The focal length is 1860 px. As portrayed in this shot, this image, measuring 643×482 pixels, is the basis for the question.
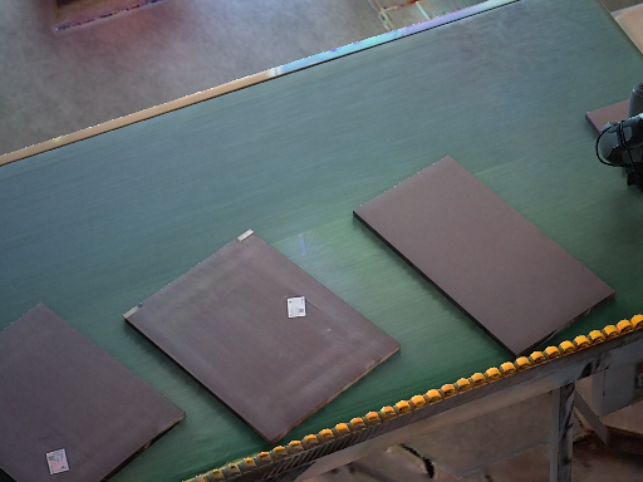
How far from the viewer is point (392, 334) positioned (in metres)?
4.29

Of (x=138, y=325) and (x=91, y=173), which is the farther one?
(x=91, y=173)

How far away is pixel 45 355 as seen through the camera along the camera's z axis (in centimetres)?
428.8

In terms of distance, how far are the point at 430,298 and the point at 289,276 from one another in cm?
33.7

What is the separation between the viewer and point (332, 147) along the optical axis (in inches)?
186.69

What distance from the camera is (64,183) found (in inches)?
185.68

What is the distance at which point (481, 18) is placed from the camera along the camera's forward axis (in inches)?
199.25

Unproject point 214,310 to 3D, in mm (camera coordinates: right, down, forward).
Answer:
(-251, 163, 4350)

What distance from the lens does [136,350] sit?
430.6 centimetres

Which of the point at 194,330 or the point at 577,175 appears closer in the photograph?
the point at 194,330

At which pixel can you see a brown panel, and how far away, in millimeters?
(422, 220), 4508 millimeters

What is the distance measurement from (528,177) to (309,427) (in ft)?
3.05

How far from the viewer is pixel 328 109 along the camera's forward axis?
484.3 centimetres

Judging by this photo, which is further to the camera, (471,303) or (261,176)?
(261,176)

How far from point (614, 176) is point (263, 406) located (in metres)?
1.10

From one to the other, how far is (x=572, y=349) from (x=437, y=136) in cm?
82.4

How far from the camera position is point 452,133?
4.75 m

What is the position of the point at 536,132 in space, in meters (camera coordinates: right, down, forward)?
(0.547, -0.276, 4.728)
